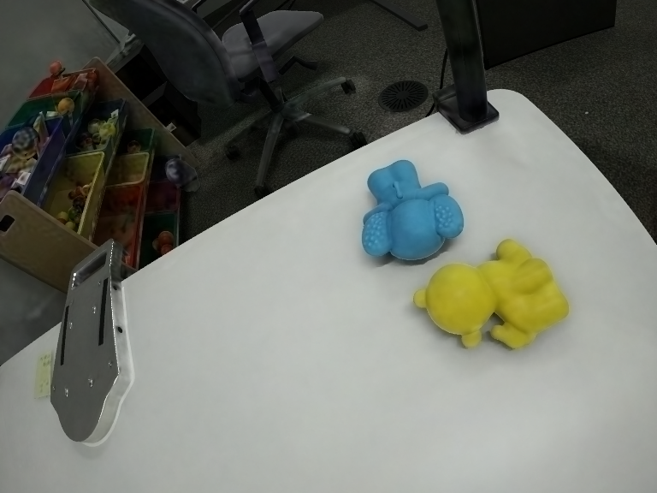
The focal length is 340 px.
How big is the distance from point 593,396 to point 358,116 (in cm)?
133.0

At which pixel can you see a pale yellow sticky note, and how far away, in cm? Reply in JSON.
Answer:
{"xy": [41, 383], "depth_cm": 38.5}

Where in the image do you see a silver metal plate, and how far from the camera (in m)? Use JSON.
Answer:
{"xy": [95, 329], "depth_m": 0.347}

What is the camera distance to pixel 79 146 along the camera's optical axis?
105.1 cm

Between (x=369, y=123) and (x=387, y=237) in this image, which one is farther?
(x=369, y=123)

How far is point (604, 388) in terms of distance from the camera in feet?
0.514

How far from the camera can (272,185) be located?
4.352 feet

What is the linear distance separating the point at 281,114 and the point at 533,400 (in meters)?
1.298

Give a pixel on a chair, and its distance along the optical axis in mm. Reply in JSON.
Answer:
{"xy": [177, 38], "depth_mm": 878}

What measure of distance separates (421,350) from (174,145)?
1616mm

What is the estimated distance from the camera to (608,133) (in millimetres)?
848

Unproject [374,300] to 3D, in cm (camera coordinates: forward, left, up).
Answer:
(25.4, -3.5, -4.1)

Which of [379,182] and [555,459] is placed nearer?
[555,459]

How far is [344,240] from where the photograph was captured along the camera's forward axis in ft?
0.953

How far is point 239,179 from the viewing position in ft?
4.708

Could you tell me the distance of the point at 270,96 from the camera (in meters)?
1.213

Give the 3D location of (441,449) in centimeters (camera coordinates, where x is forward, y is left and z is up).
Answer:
(18.4, -7.3, -13.1)

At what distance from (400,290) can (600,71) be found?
150.3 cm

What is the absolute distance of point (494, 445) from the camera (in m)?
0.172

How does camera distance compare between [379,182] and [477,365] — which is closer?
[477,365]
